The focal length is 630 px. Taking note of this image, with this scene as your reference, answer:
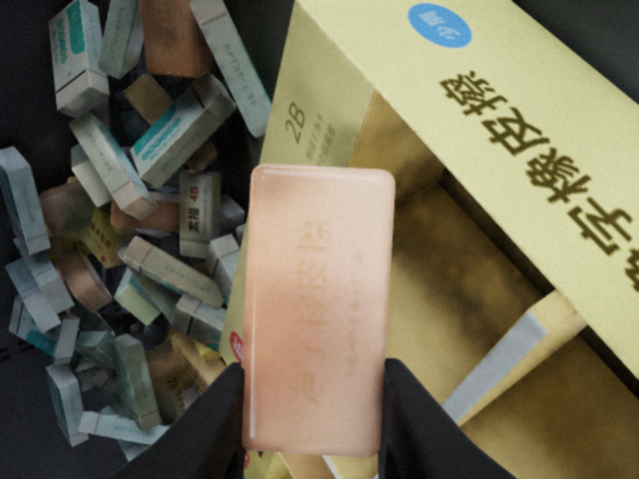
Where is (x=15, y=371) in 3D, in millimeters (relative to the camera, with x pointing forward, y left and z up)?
(470, 228, -99)

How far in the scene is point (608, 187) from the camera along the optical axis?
12.8 centimetres

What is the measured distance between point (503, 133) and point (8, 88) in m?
0.28

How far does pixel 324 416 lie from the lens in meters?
0.11

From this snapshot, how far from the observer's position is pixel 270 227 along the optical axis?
0.11 m

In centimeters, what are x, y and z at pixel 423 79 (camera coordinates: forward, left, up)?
(13.7, -2.3, 3.5)

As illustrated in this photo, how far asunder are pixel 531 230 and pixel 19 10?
11.10 inches

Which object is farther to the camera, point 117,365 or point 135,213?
point 117,365

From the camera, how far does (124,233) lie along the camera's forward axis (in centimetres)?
34.9

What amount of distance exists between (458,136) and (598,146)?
33 millimetres

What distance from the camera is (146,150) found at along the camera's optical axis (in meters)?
0.29

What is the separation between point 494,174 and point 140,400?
0.979 ft

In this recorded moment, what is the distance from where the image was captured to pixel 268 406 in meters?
0.11

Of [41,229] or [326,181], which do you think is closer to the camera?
[326,181]

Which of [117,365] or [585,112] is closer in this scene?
[585,112]

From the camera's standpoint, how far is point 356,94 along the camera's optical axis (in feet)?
0.46

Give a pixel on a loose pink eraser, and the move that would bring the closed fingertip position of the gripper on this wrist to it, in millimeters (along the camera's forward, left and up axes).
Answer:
(328, 304), offset (-9, -3, 16)

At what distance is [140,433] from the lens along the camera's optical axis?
0.37 m
